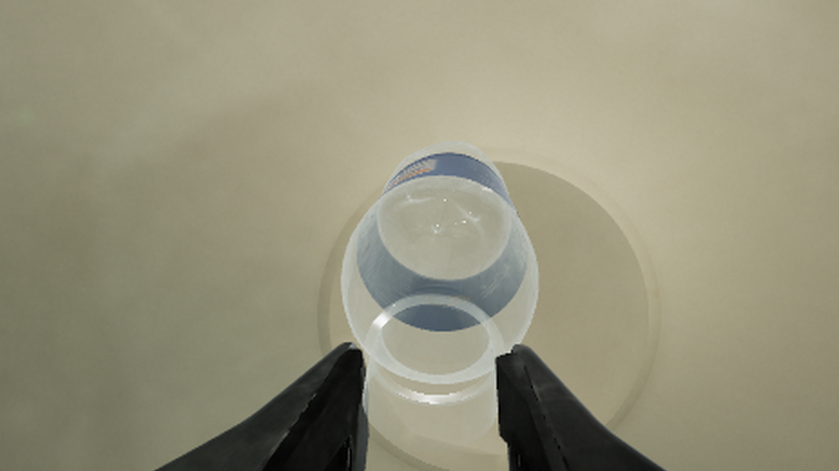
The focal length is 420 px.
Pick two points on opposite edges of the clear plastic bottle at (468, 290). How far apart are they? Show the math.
Actual size ≈ 5.1 cm
Opposite edges: (346, 314), (538, 277)
Size in the image = √((538 − 346)² + (314 − 277)²) = 196 px
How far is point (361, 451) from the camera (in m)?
0.075
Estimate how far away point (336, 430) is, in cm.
5.6
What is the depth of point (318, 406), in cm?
5.3
